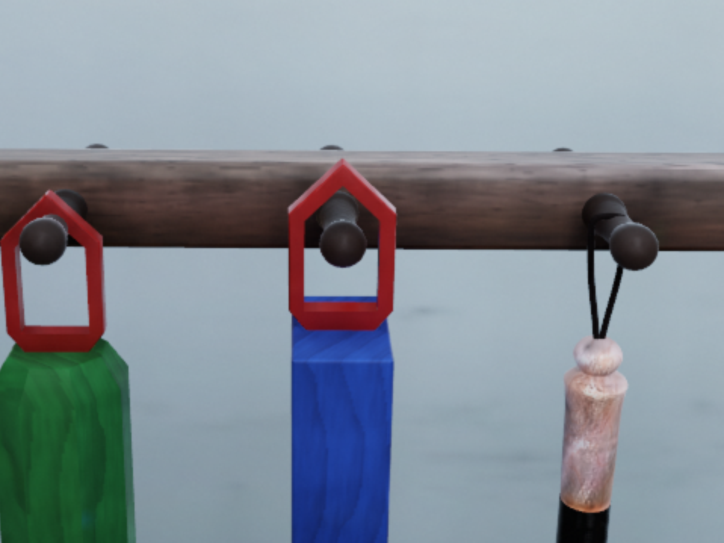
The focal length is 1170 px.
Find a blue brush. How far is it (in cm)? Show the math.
Position in the image: (355, 445)
Edges: (291, 459), (391, 459)
Size in the image = 391 − 291 = 100 px
Actual size ≈ 1.4 cm
Depth = focal length × actual size ÷ size in the image = 1170 × 1.4 ÷ 100 = 16.4 cm
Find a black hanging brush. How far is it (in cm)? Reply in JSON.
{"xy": [587, 487], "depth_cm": 18.3}
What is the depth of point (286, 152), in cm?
18.8
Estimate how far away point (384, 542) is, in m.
0.169
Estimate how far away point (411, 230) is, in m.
0.182
